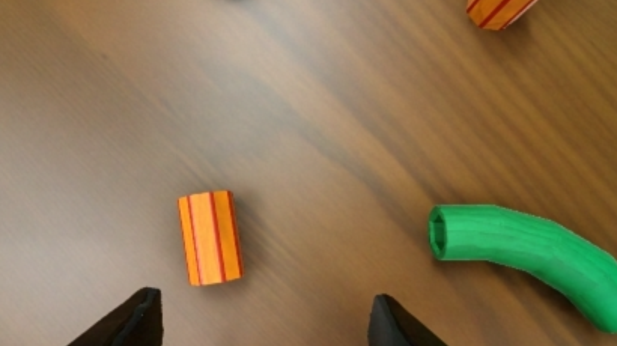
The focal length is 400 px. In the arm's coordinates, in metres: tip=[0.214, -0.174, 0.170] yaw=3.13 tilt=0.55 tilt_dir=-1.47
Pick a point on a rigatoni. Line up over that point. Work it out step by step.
Rigatoni: pixel (206, 223)
Where the gripper would land: (277, 273)
Gap right in the picture ≈ -0.026 m
Gap up in the picture ≈ 0.021 m
Picture right, in the arm's axes = (cos(yaw), sin(yaw)) = (cos(3.13), sin(3.13)) = (-1.000, 0.012)
Picture up, in the arm's axes = (-sin(yaw), cos(yaw)) = (-0.012, -1.000)
Move = gap right × picture right + gap up × picture up = -0.026 × (-1.000, 0.012) + 0.021 × (-0.012, -1.000) = (0.026, -0.021) m
Goal = tip + move = (0.214, -0.174) + (0.026, -0.021) = (0.240, -0.195) m
Length of the move = √(0.026² + (-0.021)²) = 0.033 m
Already lined up (within 0.02 m)? 0.033 ≥ 0.02, so no
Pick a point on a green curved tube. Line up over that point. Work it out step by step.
Green curved tube: pixel (492, 239)
Where the gripper would land: (277, 273)
Gap right in the picture ≈ 0.078 m
Gap up in the picture ≈ 0.018 m
Picture right, in the arm's axes = (cos(yaw), sin(yaw)) = (cos(3.13), sin(3.13)) = (-1.000, 0.012)
Picture up, in the arm's axes = (-sin(yaw), cos(yaw)) = (-0.012, -1.000)
Move = gap right × picture right + gap up × picture up = 0.078 × (-1.000, 0.012) + 0.018 × (-0.012, -1.000) = (-0.078, -0.017) m
Goal = tip + move = (0.214, -0.174) + (-0.078, -0.017) = (0.136, -0.191) m
Length of the move = √((-0.078)² + (-0.017)²) = 0.080 m
Already lined up (within 0.02 m)? 0.080 ≥ 0.02, so no
